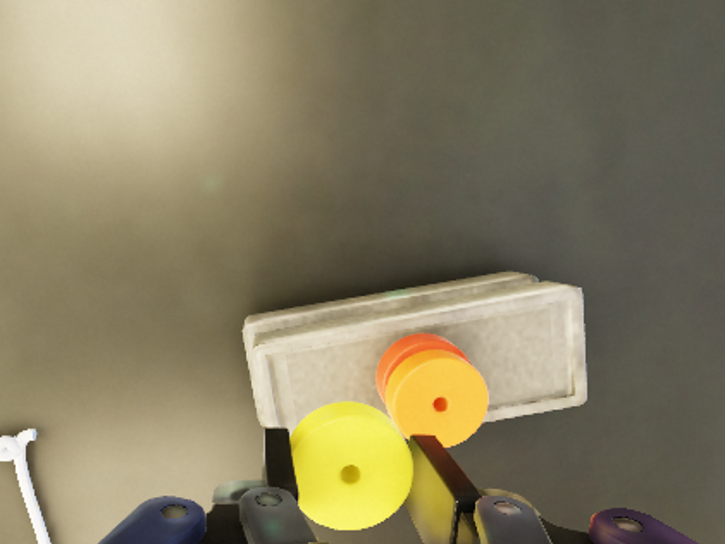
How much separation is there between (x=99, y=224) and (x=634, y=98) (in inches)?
9.49

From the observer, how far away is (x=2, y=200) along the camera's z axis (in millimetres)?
247

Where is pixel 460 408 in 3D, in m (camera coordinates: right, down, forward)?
(0.032, 0.049, 0.216)

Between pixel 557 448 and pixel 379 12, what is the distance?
0.730 feet

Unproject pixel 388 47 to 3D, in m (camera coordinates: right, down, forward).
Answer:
(0.008, -0.093, 0.273)

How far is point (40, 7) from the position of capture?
0.789ft

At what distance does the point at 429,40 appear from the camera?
0.276 meters

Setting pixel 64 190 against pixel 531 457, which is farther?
pixel 531 457

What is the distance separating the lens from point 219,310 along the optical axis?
274 millimetres

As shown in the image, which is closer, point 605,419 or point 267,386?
point 267,386

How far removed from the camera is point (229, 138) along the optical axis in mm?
264

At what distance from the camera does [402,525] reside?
1.017ft

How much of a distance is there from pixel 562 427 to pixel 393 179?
0.151m

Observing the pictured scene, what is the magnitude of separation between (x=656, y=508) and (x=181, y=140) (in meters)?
0.302

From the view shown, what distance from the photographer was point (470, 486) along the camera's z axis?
13.8cm

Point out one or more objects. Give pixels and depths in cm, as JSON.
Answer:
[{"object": "orange disc", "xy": [450, 386], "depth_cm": 21.4}, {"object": "yellow disc", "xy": [355, 448], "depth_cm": 15.8}]

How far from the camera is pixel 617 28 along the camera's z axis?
11.48 inches
